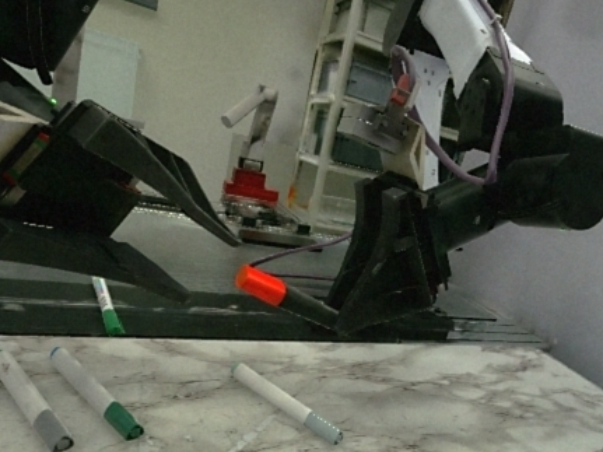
- Please give distance of the green capped white pen at (x=97, y=391) from the red-orange highlighter cap at (x=249, y=283).
(A) 0.828 m
(B) 0.448 m
(C) 0.131 m
(D) 0.243 m
- C
- Please give distance of pixel (x=176, y=325) from pixel (x=412, y=356).
(A) 0.916 m
(B) 0.602 m
(C) 0.260 m
(D) 0.396 m
- C
- Please give distance of pixel (x=2, y=46) from pixel (x=371, y=329).
(A) 0.414 m
(B) 0.710 m
- A
- Please give distance of pixel (x=419, y=360) from pixel (x=16, y=335).
(A) 0.177 m
(B) 0.385 m
(C) 0.081 m
(D) 0.037 m
- B
- By how much does the camera's distance to pixel (x=419, y=360) exceed its distance to the red-orange highlighter cap at (x=249, y=283)?
(A) 0.168 m
(B) 0.340 m
- A
- quick q: the green capped white pen at (x=97, y=391) under 0.6 m from the cam?
(A) Yes
(B) No
- A
- Given 0.2 m, is pixel (x=371, y=329) nearer the camera than that?
(A) No
(B) Yes
- A
- I want to know how far pixel (x=16, y=335) is from the camera.
(A) 1.476 m
(B) 0.786 m
(C) 0.419 m
- C
